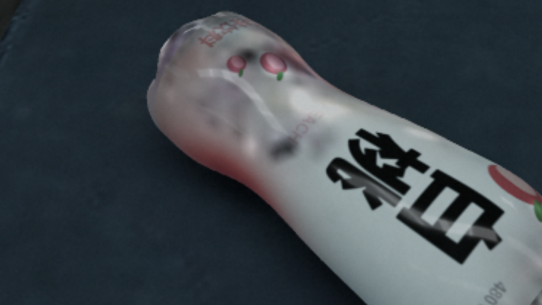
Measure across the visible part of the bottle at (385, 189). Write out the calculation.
True span ≈ 6.0 cm
Endpoints: (332, 271), (426, 129)
Apparent span = √((426 - 332)² + (271 - 129)²) = 170 px
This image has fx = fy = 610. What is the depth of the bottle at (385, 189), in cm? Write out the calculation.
Depth = focal length × true span / apparent span = 610 × 6.0 / 170 = 21.5 cm
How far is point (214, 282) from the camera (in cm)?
25.4
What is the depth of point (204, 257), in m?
0.262
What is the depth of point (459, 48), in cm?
31.9
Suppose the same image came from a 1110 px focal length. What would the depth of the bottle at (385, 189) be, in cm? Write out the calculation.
Depth = focal length × true span / apparent span = 1110 × 6.0 / 170 = 39.2 cm
